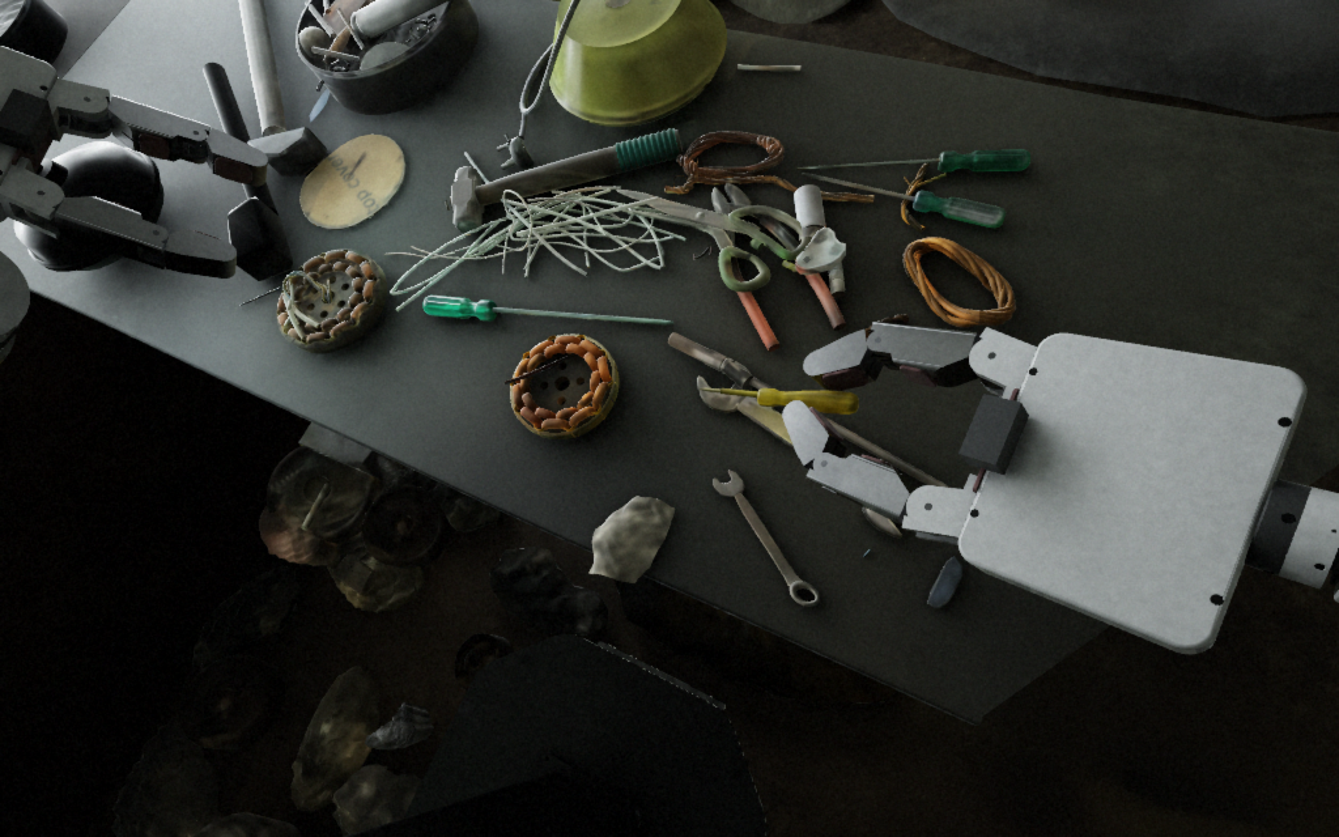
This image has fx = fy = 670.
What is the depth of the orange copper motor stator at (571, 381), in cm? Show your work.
True size ≈ 11.2 cm
Opposite edges: (517, 418), (611, 355)
Apparent size = √((611 - 517)² + (418 - 355)²) = 113 px
Depth = focal length · true size / apparent size = 670 · 11.2 / 113 = 66.4 cm
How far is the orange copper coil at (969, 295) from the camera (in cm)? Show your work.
True size ≈ 11.6 cm
Opposite edges: (911, 243), (1001, 324)
Apparent size = √((1001 - 911)² + (324 - 243)²) = 121 px
Depth = focal length · true size / apparent size = 670 · 11.6 / 121 = 64.2 cm
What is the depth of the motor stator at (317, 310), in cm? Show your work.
True size ≈ 13.4 cm
Opposite edges: (282, 336), (379, 266)
Apparent size = √((379 - 282)² + (336 - 266)²) = 120 px
Depth = focal length · true size / apparent size = 670 · 13.4 / 120 = 74.8 cm
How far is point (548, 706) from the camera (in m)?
1.07
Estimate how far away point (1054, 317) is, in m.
0.61
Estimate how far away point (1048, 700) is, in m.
1.14
